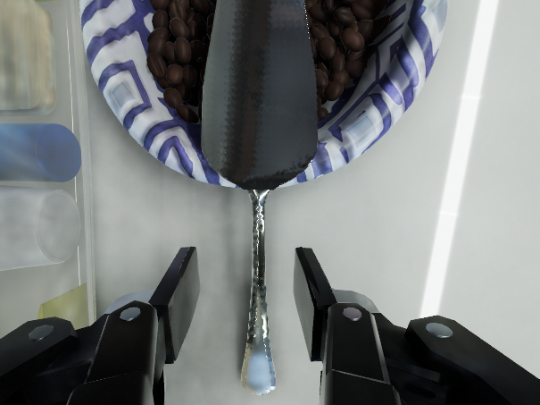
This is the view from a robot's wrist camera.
How far away is the metal spatula at pixel (x=240, y=72) from the hand's fingertips, in mm? Answer in a sentence.
Right now, the metal spatula at pixel (x=240, y=72) is 79 millimeters from the gripper tips.
Along the line the hand is pointing, how far ahead of the fingertips does pixel (x=201, y=306) lie, in mm? Answer in a sentence.
Moving straight along its axis, the tool tip reaches the level of pixel (x=201, y=306) after 27 millimeters.
what's the side-to-side gap from the fingers to pixel (x=201, y=306)
Use mm. Answer in a sentence.
The side-to-side move that centers the gripper on pixel (x=201, y=306) is 27 millimeters left.
Which is closer to your fingertips, pixel (x=237, y=4) or pixel (x=536, y=342)? Answer in a sentence.
When pixel (x=237, y=4) and pixel (x=536, y=342) are compared by distance to the fingertips, the closer is pixel (x=237, y=4).
